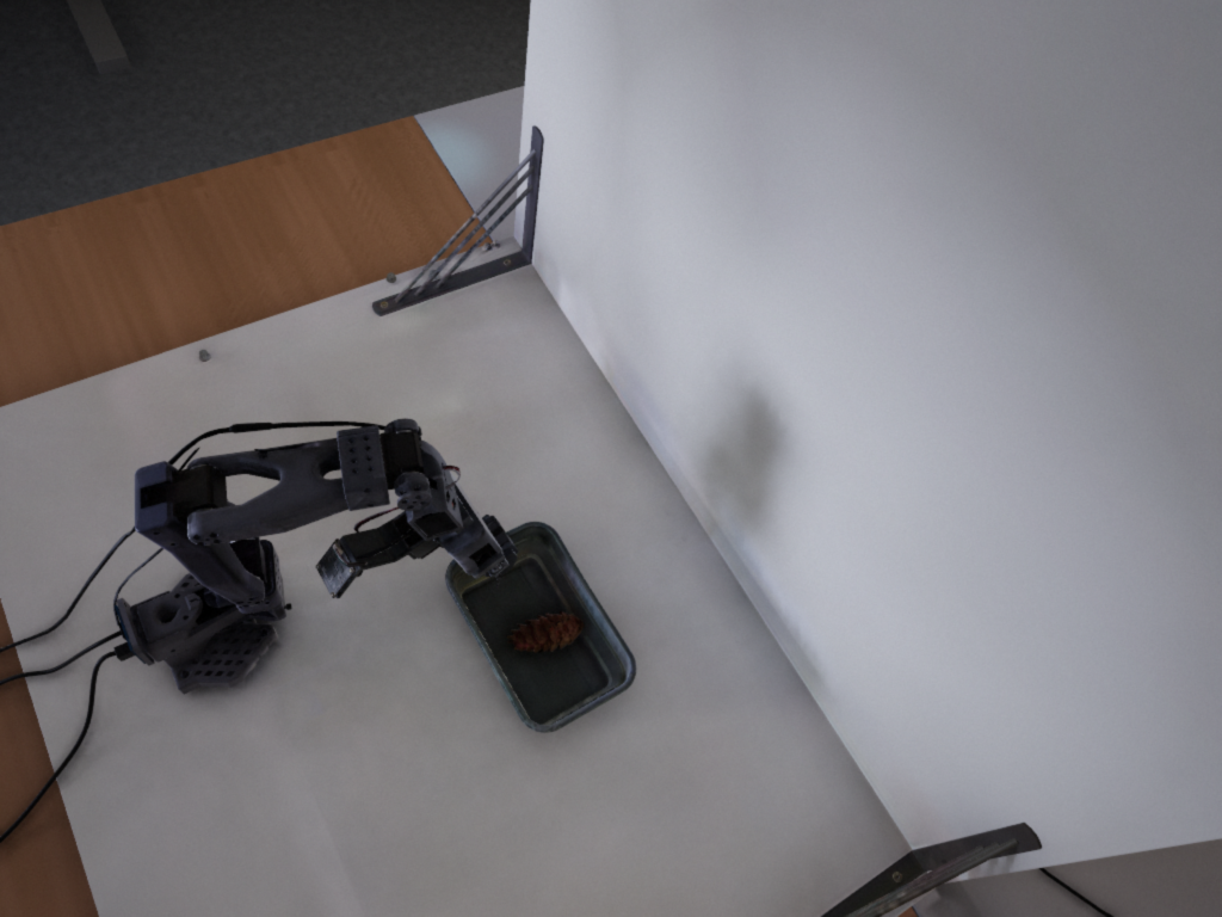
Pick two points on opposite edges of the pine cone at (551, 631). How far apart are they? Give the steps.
Real size ≈ 6.7 cm
Edges: (507, 636), (582, 628)
Size in pixels = √((582 - 507)² + (636 - 628)²) = 75 px
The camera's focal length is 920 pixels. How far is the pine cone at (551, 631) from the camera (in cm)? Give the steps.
Distance = focal length · real size / size in pixels = 920 · 6.7 / 75 = 82.2 cm
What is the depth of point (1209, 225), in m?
0.377
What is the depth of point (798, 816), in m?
0.810
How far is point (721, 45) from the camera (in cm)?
60.7
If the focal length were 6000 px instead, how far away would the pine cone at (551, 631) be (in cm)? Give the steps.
Distance = focal length · real size / size in pixels = 6000 · 6.7 / 75 = 536.0 cm
